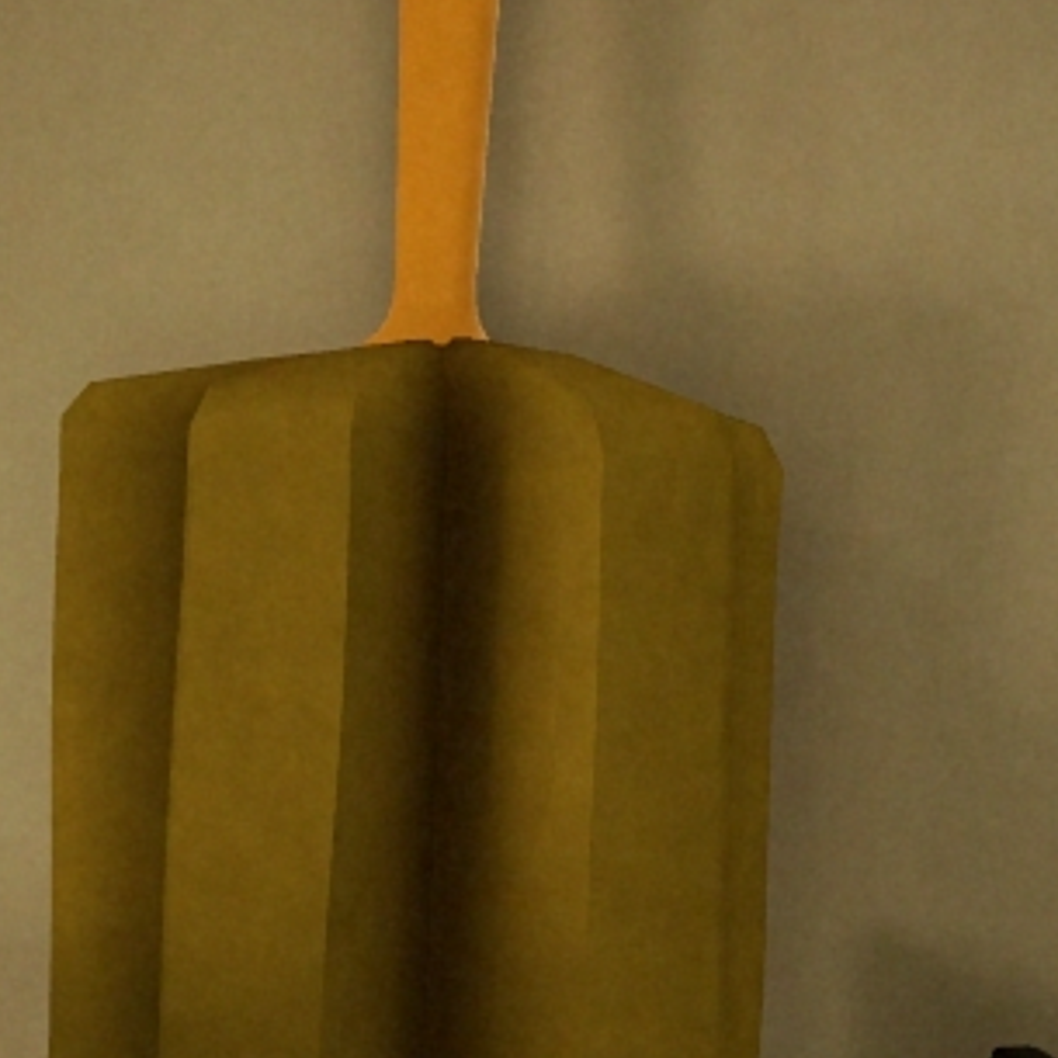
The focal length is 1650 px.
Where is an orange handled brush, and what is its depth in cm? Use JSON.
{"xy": [424, 601], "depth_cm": 11.0}
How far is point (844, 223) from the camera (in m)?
0.136
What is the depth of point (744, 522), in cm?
12.3
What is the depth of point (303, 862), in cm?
10.2
